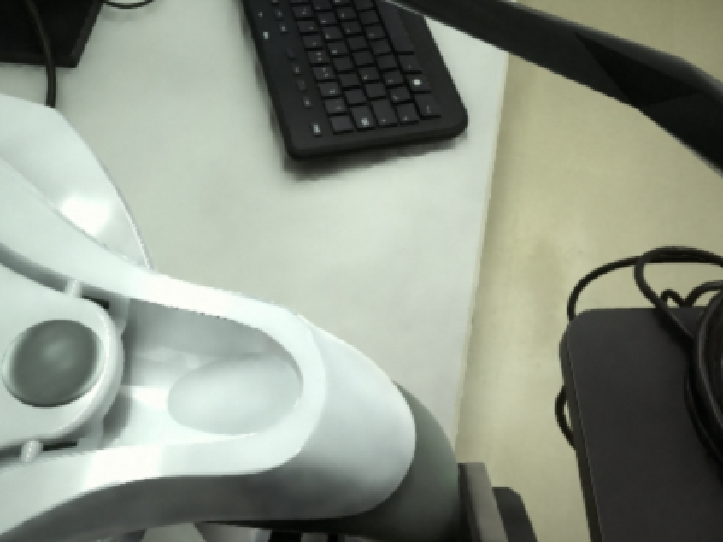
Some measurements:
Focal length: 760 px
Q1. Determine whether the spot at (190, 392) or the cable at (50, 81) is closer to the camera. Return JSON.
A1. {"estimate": "spot at (190, 392)"}

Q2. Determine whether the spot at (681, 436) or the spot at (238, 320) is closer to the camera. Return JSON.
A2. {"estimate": "spot at (238, 320)"}

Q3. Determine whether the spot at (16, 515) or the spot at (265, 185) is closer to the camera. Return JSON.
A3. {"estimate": "spot at (16, 515)"}

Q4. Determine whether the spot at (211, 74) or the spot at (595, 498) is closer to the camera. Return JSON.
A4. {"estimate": "spot at (595, 498)"}

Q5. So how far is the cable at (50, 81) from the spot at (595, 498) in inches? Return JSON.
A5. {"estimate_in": 21.2}

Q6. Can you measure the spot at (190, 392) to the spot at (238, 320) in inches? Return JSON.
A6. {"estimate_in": 0.6}

